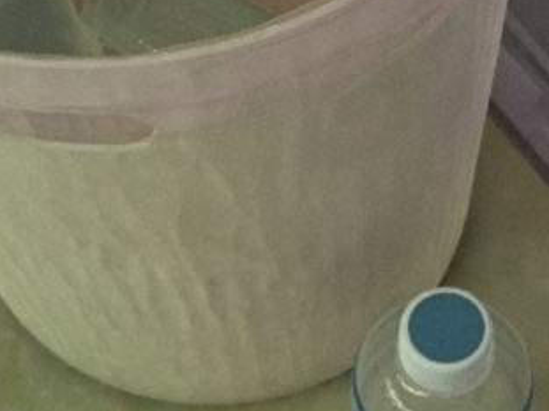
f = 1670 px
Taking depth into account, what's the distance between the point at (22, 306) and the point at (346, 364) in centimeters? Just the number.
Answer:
13.6
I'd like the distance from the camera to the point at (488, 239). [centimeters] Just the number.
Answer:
73.3
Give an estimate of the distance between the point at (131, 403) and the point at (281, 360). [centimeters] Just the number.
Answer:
8.1
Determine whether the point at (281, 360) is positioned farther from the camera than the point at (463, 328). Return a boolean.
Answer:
True
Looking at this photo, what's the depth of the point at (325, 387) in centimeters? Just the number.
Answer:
70.7
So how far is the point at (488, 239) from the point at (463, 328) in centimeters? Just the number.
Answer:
20.4
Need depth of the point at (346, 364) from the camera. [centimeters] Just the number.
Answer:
70.0
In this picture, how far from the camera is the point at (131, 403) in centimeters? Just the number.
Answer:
71.1
